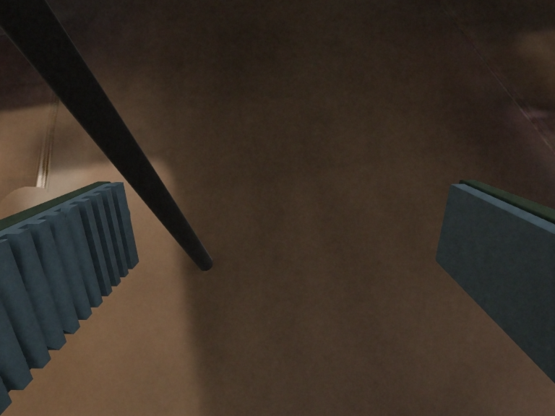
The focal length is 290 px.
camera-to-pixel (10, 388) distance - 46 millimetres.
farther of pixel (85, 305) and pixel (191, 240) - Pixel (191, 240).
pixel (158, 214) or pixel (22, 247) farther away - Pixel (158, 214).
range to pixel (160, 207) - 367 millimetres.
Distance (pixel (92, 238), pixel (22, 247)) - 17 millimetres.
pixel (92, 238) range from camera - 64 millimetres.
